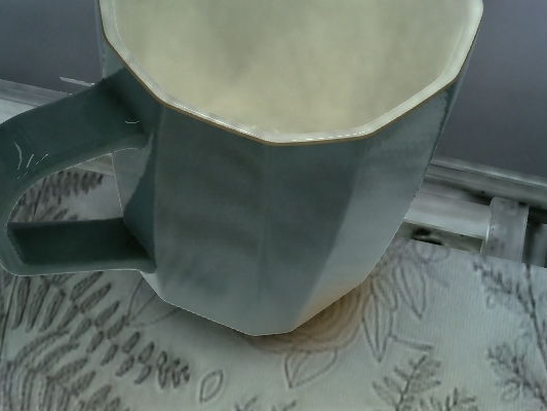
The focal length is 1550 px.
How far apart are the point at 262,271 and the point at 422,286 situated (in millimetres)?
79

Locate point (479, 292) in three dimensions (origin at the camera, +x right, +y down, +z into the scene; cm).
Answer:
(5.6, 2.4, 42.3)

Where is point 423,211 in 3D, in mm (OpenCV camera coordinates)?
(44, 2, 453)

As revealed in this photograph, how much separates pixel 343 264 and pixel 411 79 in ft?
0.157

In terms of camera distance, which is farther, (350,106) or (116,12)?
(350,106)

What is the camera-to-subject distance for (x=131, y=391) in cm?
39.9

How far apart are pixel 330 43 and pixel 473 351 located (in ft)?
0.298

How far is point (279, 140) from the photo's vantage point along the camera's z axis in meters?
0.306

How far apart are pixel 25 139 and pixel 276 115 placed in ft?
0.407

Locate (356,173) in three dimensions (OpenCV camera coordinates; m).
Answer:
(0.017, -0.007, 0.320)

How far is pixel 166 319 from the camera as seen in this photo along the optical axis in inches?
16.15

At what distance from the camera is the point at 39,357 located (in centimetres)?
40.2

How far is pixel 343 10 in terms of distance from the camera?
386 millimetres

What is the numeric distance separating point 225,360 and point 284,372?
16 millimetres

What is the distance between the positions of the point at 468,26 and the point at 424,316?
0.377ft

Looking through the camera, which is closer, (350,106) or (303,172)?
(303,172)

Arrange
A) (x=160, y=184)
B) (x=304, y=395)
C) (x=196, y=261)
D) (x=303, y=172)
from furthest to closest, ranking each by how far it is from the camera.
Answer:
(x=304, y=395) > (x=196, y=261) > (x=160, y=184) > (x=303, y=172)

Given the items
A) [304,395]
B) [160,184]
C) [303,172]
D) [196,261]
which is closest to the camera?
[303,172]

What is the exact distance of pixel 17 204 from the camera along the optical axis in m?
0.424

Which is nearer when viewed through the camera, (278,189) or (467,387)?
(278,189)

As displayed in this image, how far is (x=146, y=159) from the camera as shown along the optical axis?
33.2 cm

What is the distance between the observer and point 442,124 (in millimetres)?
333

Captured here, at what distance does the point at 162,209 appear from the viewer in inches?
13.64
